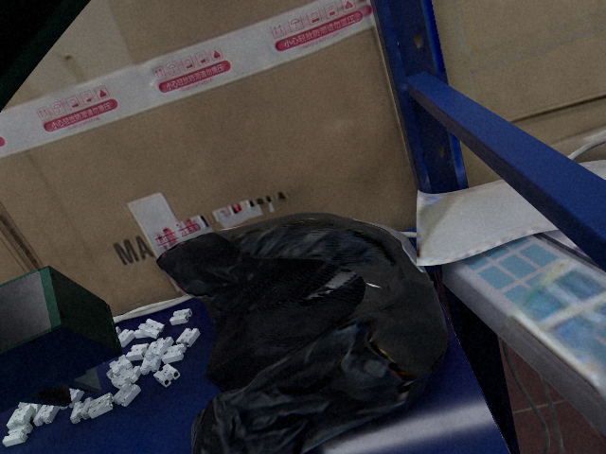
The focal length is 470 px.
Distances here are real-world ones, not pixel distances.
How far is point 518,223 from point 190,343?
347mm

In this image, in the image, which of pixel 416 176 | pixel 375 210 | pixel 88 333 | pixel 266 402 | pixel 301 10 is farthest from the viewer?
pixel 375 210

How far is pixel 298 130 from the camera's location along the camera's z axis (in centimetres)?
51.4

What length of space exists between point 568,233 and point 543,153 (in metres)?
0.060

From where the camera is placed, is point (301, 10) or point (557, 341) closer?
point (557, 341)

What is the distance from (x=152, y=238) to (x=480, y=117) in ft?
1.325

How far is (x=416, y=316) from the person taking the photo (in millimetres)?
342

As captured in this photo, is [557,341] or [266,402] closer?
[557,341]

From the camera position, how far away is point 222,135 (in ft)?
1.689

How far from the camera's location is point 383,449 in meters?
0.321

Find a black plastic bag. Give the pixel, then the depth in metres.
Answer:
[342,299], 0.475 metres

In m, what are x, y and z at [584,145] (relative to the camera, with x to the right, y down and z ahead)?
(0.313, -0.091, 0.525)

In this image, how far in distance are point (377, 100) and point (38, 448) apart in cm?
48.1

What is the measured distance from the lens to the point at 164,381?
1.486 feet

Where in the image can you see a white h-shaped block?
(80, 410)

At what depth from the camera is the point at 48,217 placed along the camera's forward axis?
553mm

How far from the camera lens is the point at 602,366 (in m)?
0.286

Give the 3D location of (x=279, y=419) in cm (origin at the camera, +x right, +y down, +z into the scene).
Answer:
(-1.7, 13.8, 33.7)

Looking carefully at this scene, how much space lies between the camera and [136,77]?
0.491m
